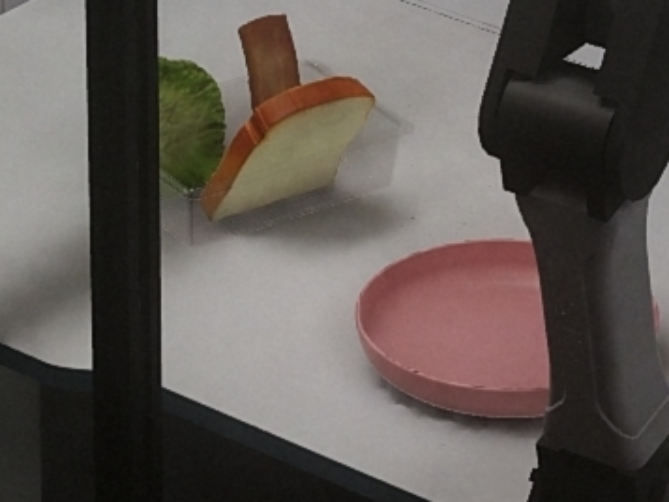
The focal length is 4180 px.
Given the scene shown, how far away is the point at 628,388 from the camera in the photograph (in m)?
2.364

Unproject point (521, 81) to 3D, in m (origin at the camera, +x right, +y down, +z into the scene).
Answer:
(0.101, -0.092, 2.256)

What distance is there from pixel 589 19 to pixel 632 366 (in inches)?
8.30

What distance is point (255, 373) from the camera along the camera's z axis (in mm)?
2825

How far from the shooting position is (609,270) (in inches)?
90.49

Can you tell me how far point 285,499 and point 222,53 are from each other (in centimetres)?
74.6

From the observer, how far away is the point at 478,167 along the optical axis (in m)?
3.089

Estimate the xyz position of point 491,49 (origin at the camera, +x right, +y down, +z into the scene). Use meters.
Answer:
(0.123, -0.157, 3.262)

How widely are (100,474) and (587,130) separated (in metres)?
0.463

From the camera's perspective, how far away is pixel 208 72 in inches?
126.86

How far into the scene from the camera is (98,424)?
2526mm

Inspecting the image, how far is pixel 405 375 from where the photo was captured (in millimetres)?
2766

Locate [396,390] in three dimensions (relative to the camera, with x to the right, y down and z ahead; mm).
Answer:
(42, 94, 2808)

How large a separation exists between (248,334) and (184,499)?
2.940ft

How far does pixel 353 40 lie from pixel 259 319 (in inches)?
17.48

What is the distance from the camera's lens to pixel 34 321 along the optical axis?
288.4cm

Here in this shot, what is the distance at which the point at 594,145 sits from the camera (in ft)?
7.317
